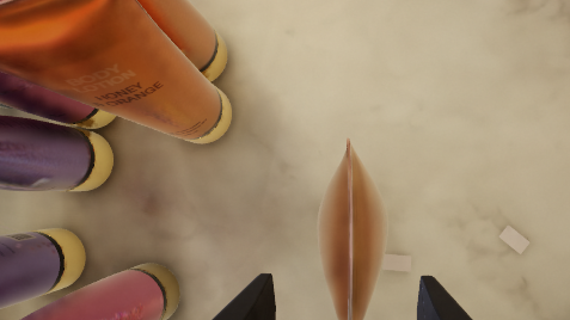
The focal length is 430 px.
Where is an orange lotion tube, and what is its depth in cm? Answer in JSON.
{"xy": [354, 233], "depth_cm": 14.4}
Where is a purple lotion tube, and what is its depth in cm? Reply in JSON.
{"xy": [22, 257], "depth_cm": 27.1}
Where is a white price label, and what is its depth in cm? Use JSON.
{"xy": [400, 265], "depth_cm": 32.9}
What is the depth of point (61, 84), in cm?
18.9
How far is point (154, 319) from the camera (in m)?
0.289
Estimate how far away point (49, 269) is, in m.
0.292
